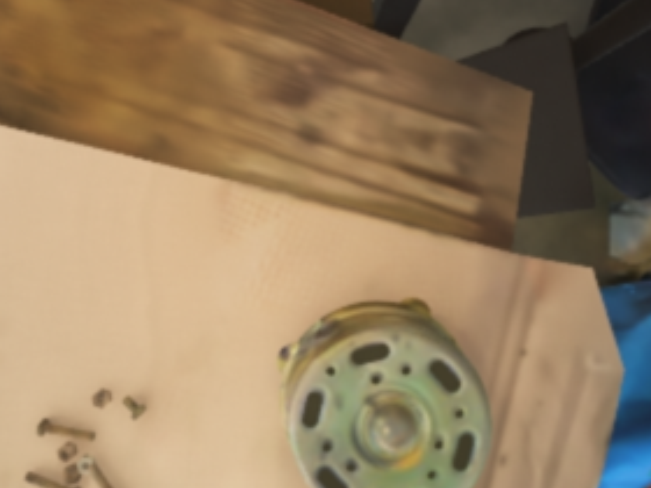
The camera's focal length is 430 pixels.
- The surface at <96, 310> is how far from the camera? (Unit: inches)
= 7.2
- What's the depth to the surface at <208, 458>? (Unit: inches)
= 7.4
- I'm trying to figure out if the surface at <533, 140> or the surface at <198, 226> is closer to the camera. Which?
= surface at <198, 226>
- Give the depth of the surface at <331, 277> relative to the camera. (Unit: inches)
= 7.5
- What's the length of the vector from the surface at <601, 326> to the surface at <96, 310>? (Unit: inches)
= 8.7
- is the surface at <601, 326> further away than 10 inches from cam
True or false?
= false
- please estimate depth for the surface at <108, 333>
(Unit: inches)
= 7.2
